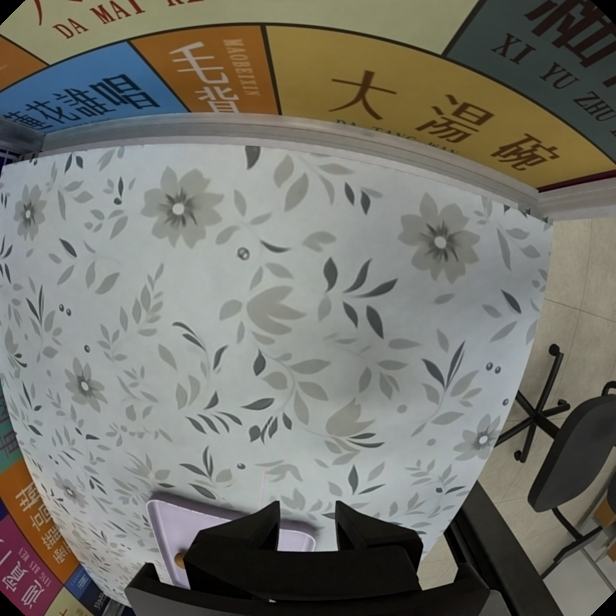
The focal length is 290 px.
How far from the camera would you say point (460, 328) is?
0.771 feet

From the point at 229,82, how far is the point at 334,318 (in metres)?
0.227

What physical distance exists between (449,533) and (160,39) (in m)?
0.920

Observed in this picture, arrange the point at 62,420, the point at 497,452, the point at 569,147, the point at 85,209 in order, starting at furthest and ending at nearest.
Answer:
the point at 497,452 > the point at 62,420 > the point at 85,209 > the point at 569,147

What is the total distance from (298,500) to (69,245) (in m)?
0.370

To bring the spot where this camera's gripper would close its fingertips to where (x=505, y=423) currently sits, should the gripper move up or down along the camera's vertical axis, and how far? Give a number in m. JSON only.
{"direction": "down", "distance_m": 0.441}

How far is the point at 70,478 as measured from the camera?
11.11 inches

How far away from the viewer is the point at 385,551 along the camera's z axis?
6.4 cm

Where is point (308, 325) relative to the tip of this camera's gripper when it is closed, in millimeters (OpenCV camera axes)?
(0, -102, 97)

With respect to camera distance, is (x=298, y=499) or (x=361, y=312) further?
(x=298, y=499)

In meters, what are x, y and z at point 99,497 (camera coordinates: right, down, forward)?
(-0.312, 0.284, 0.285)

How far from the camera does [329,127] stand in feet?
0.829

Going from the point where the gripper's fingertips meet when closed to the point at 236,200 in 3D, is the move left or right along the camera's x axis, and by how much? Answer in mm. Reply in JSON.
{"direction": "left", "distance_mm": 58}

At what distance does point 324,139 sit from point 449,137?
0.126 m

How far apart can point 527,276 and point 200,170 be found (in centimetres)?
31.9

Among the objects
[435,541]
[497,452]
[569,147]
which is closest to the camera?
[569,147]

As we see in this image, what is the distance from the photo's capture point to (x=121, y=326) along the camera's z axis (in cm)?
23.8

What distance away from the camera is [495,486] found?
45.63 inches

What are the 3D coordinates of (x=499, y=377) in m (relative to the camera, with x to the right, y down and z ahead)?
(0.195, 0.070, 0.243)

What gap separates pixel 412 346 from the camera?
0.780 ft

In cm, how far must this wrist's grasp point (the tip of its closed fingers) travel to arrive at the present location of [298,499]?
16.3

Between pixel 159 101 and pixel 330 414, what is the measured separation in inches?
14.09

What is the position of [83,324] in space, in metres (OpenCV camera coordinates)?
(-0.236, 0.017, 0.238)

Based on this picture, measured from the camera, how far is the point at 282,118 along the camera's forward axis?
0.824ft

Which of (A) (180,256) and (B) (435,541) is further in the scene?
(B) (435,541)

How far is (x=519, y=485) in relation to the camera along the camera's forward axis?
1168mm

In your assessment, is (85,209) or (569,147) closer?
(569,147)
